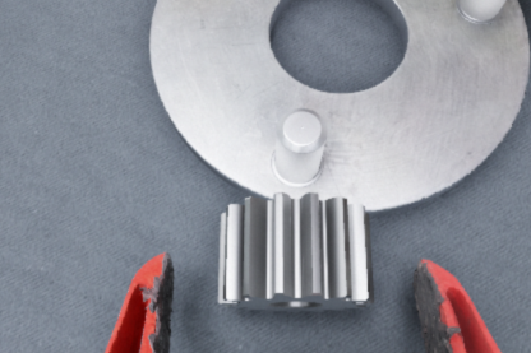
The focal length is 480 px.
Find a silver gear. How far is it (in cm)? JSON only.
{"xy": [261, 273], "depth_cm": 11.9}
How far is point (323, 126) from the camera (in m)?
0.14
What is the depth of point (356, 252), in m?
0.12
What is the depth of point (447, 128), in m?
0.16
